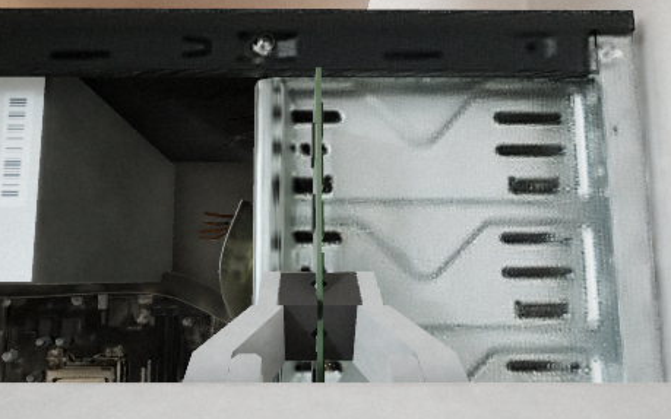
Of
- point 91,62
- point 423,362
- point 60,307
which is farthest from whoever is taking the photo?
point 60,307

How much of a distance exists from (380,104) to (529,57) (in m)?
0.050

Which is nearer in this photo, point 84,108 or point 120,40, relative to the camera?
point 120,40

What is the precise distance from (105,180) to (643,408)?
0.657 ft

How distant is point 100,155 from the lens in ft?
0.587

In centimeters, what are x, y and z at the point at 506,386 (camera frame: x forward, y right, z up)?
(6.5, 2.7, -2.8)

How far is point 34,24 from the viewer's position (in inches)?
5.17

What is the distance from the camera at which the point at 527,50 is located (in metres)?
0.146

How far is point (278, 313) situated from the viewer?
92 mm

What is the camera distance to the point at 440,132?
0.149 meters

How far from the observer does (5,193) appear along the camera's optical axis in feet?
0.440

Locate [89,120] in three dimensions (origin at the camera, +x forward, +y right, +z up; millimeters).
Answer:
(171, -107, 39)

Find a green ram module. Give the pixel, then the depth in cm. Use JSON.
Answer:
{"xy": [317, 174], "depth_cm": 10.4}

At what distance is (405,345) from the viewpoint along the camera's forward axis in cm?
8.3

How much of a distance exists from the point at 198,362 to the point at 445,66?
119mm

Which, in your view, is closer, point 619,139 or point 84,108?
point 619,139

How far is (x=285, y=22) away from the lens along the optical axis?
0.140 metres

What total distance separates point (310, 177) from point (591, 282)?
0.336ft
